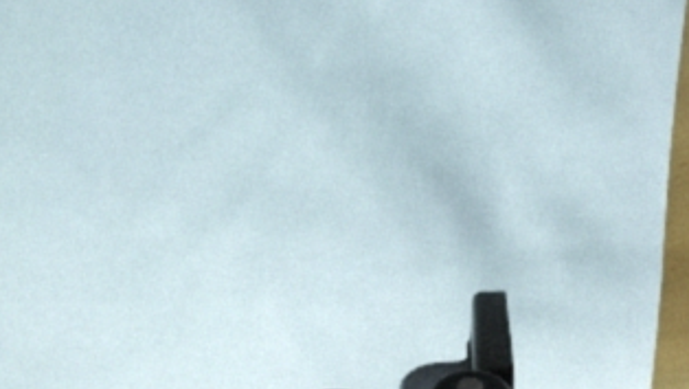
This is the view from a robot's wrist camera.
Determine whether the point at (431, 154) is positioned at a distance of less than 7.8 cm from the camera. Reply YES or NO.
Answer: NO
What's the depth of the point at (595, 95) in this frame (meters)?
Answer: The camera is 0.167 m from the point at (595, 95).
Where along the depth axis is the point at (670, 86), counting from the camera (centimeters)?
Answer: Somewhere near 16.4 cm.
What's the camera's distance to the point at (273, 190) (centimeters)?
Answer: Roughly 18.4 cm from the viewpoint.
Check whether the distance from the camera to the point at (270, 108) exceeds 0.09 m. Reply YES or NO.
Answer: YES
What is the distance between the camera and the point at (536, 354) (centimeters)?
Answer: Estimated at 18.8 cm.
